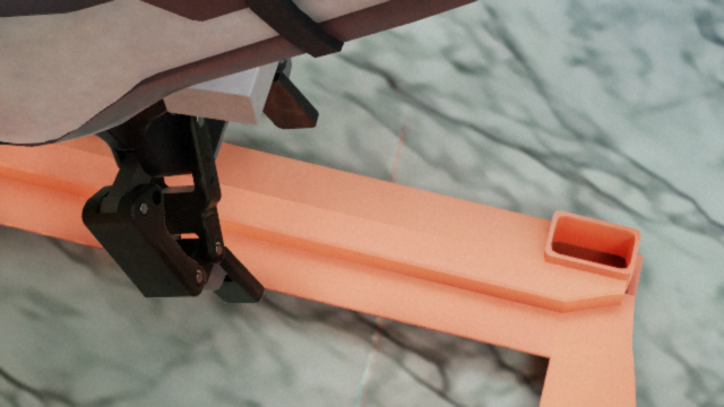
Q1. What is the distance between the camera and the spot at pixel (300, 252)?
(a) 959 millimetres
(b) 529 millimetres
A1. a

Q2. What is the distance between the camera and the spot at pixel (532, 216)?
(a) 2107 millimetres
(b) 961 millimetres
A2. b

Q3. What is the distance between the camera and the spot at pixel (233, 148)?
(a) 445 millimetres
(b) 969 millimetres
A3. b

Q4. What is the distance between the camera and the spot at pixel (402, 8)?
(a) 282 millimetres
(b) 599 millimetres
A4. b

